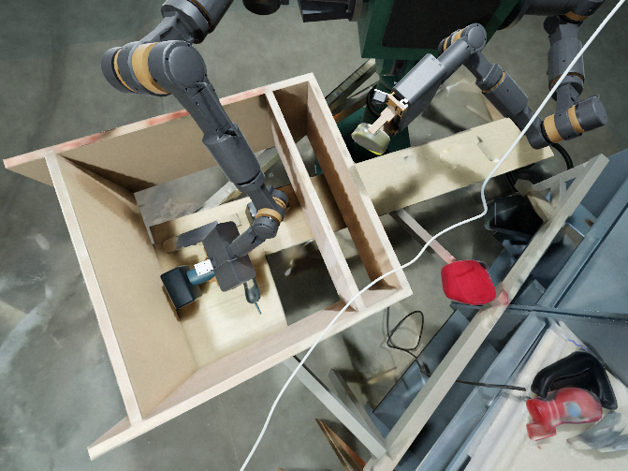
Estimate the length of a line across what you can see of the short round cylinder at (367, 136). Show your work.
Actual span ~ 6.5 cm
Edge pixels: (355, 130), (387, 146)
Span in pixels = sqrt((387 - 355)**2 + (146 - 130)**2) = 36 px
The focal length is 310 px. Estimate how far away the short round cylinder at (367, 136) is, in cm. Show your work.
Depth = focal length * actual span / span in pixels = 310 * 6.5 / 36 = 56.0 cm
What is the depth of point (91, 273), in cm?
54.3
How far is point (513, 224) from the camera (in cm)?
130.9
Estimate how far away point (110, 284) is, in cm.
57.8
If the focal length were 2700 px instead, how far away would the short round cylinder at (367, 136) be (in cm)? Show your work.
Depth = focal length * actual span / span in pixels = 2700 * 6.5 / 36 = 487.5 cm
